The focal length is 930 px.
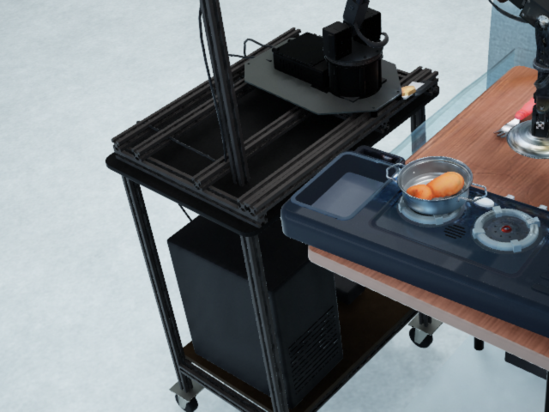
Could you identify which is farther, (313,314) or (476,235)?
(313,314)

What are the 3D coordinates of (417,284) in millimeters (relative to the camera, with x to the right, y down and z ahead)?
(184, 101, 1192)

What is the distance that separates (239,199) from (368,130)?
26.5 cm

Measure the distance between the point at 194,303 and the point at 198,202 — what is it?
0.357m

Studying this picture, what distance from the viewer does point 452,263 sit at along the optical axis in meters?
1.160

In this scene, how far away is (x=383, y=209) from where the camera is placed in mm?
1265

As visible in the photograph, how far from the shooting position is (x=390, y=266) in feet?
3.955

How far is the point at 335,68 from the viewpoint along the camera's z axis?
4.944ft

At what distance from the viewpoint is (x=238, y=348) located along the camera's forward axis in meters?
1.737

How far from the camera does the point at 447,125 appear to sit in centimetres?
148.4

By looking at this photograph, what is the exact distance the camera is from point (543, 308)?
1.082m

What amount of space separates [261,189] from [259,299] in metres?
0.203

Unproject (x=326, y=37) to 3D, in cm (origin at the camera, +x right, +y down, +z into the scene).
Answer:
(8.3, -26.9, 147.9)

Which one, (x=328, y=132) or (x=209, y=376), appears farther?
(x=209, y=376)

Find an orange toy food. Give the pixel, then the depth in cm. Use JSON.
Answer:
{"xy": [456, 183], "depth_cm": 124.1}

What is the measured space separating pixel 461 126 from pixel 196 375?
745 mm

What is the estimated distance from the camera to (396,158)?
1.371 metres

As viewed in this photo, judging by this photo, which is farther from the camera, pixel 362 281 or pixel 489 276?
pixel 362 281
